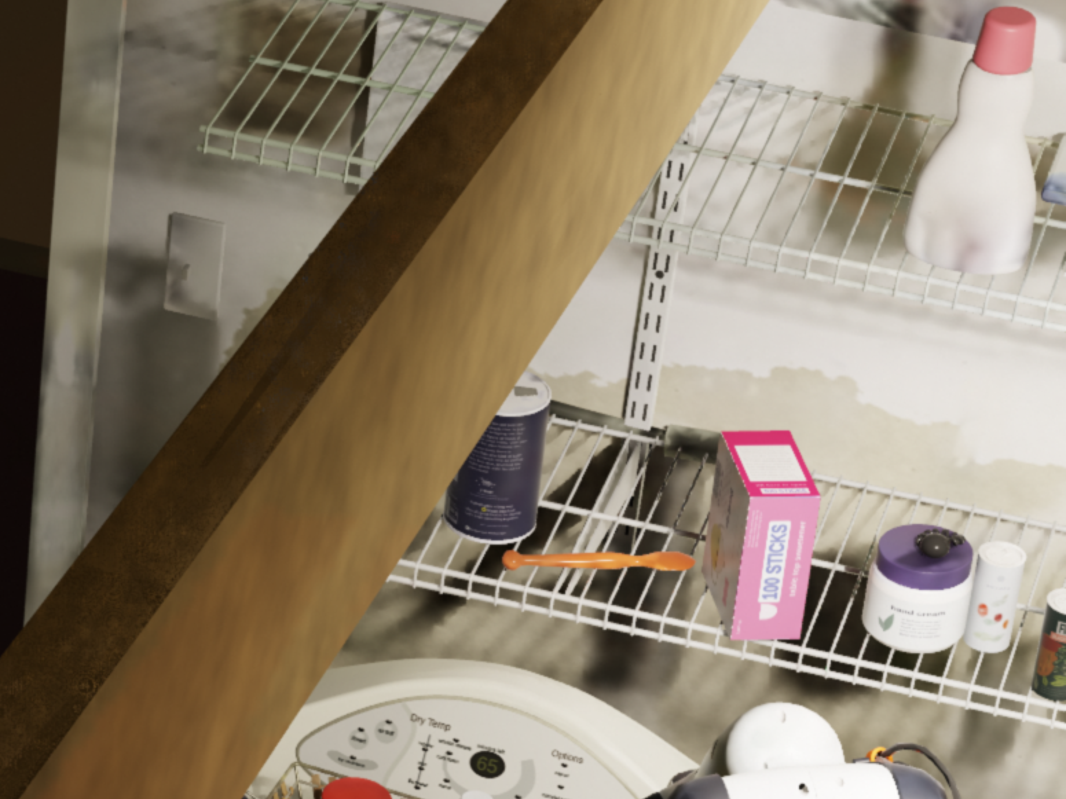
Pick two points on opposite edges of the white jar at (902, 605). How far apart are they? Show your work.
Physical size ≈ 9.0 cm
Endpoints: (865, 600), (966, 616)
Size in pixels = √((966 − 865)² + (616 − 600)²) = 102 px
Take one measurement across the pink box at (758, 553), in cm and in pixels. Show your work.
Physical size ≈ 18.7 cm
Endpoints: (747, 639), (775, 430)
Size in pixels = √((775 − 747)² + (639 − 430)²) = 211 px
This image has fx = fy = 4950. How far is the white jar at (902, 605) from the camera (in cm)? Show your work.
Depth = focal length × physical size / size in pixels = 4950 × 9.0 / 102 = 436.8 cm
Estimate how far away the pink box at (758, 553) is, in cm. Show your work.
Depth = focal length × physical size / size in pixels = 4950 × 18.7 / 211 = 438.7 cm
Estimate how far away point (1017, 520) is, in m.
4.58
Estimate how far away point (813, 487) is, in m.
4.30
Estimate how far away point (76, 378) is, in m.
4.82
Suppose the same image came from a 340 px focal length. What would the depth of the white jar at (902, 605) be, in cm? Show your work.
Depth = focal length × physical size / size in pixels = 340 × 9.0 / 102 = 30.0 cm
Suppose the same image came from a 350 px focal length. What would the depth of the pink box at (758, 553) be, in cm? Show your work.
Depth = focal length × physical size / size in pixels = 350 × 18.7 / 211 = 31.0 cm
